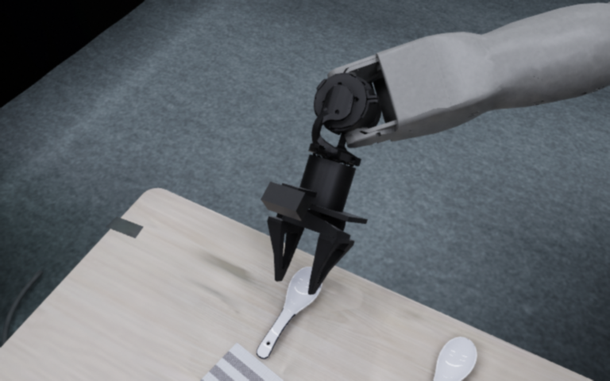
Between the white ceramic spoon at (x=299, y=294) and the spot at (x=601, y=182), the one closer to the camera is the white ceramic spoon at (x=299, y=294).
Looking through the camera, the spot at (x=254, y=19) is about 224 centimetres away.
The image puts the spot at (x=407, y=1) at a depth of 234 centimetres.
